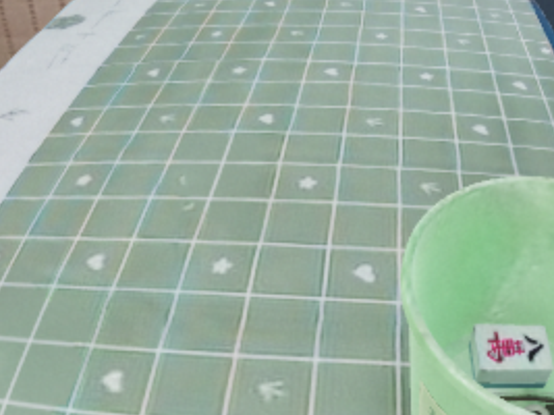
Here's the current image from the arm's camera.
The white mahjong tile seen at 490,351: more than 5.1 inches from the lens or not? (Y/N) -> Y
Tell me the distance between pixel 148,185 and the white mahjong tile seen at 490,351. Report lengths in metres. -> Estimated: 0.303 metres.
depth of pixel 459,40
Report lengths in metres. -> 0.661 metres, roughly.
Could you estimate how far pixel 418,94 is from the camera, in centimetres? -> About 56.5 centimetres.
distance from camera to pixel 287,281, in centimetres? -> Pixel 287,281 sits about 39.1 centimetres away.
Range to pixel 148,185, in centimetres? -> About 48.3 centimetres.
